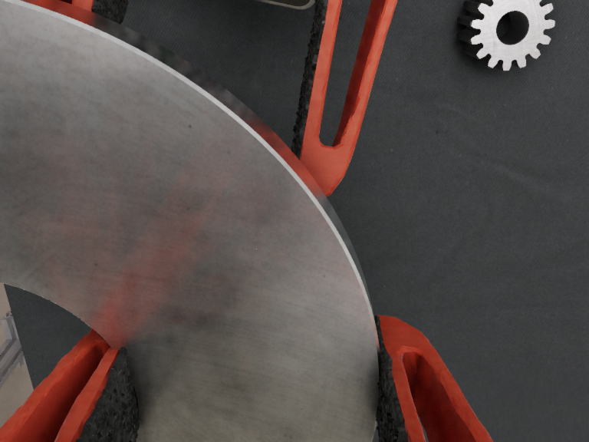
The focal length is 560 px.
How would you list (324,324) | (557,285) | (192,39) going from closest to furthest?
(324,324) → (192,39) → (557,285)

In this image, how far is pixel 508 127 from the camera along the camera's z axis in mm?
321

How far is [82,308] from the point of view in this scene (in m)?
0.09

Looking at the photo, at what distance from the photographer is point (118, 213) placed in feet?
0.27

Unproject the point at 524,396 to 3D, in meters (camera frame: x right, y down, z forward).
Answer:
(0.166, 0.126, 0.402)

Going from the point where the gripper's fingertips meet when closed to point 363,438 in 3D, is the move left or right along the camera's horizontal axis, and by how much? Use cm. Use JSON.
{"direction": "right", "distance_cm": 1.9}

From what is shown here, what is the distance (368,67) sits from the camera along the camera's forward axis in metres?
0.09

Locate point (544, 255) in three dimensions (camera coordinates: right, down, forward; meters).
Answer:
(0.158, 0.022, 0.355)

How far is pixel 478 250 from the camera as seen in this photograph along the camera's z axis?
354 mm

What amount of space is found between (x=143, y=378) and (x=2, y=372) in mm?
1378

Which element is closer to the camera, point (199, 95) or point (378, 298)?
point (199, 95)

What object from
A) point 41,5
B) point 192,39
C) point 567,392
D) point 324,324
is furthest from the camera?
point 567,392

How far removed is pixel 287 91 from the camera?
0.31 m

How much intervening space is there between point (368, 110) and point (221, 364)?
245mm

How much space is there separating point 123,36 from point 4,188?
0.03 meters

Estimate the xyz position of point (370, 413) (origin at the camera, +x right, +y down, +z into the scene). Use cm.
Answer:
(1.4, 3.4, 10.0)

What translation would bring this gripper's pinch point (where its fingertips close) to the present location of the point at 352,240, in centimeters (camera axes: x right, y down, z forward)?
(4.3, -1.2, 23.9)

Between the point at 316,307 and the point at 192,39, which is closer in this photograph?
the point at 316,307

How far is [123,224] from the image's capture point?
0.08 metres

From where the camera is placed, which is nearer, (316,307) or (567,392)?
(316,307)

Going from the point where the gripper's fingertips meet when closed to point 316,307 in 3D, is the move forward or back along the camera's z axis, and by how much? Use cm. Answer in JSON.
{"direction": "back", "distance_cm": 2.2}

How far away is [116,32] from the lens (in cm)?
7.4

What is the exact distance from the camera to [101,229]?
8.4cm

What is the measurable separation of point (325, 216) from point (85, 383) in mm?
50

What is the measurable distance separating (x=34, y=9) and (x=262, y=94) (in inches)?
9.77

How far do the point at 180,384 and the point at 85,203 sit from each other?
0.04 meters

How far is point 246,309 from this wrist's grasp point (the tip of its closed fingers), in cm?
2.4
